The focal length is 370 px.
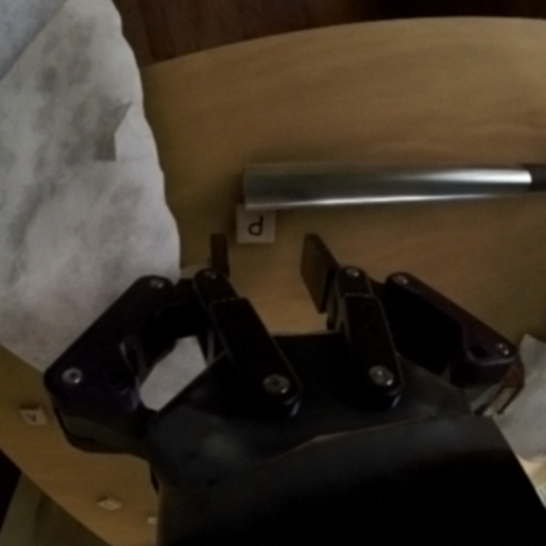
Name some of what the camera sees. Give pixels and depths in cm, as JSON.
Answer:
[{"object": "white towel", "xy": [34, 117], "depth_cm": 12.7}]

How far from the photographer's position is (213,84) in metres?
0.15

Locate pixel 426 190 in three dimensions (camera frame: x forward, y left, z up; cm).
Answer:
(16.1, -7.4, 3.6)

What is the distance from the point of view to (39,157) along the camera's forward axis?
0.443 feet

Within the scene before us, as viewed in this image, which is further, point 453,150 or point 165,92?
point 453,150

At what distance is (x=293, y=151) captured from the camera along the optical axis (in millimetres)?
170

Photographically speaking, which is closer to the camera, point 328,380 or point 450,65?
point 328,380

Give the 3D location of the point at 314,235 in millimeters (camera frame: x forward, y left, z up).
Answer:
(171, -20, 17)

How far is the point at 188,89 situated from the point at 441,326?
5.58 inches

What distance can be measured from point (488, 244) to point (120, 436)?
0.782 feet

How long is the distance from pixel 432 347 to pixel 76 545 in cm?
108.6

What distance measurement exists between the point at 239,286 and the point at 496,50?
0.673 feet

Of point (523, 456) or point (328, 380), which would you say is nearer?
point (328, 380)

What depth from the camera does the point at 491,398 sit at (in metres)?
0.10

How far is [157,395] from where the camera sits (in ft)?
0.67

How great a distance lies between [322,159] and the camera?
0.17m

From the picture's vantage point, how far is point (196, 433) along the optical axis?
72mm

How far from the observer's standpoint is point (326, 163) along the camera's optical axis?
0.521 feet
